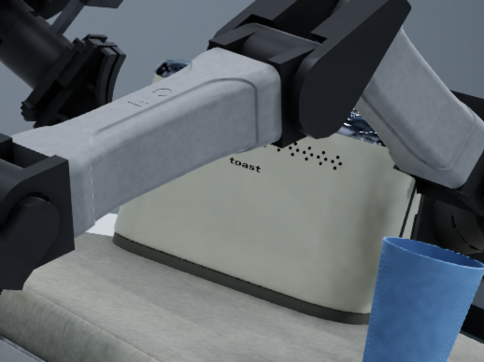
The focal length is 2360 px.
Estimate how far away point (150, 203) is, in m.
2.082
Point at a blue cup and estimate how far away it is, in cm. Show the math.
Location: (428, 320)
Opposite edges: (372, 307), (457, 336)
Size in pixels = √((457 - 372)² + (336 - 307)²) = 90 px
True size ≈ 6.8 cm
Distance from the camera = focal length × true size / size in pixels = 2360 × 6.8 / 90 = 178.3 cm
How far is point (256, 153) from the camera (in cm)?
203.6
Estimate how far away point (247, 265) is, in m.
2.045
